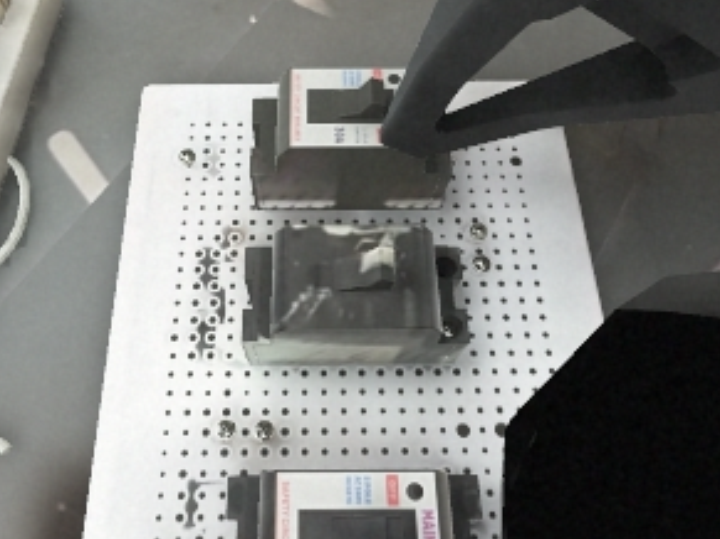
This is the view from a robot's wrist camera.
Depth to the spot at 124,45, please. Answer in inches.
10 in

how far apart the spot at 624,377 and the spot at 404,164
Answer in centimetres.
17 cm

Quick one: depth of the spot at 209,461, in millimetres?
173 mm

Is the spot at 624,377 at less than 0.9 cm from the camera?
no

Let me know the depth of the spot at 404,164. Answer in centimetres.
19 cm

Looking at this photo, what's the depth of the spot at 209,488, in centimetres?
17 cm

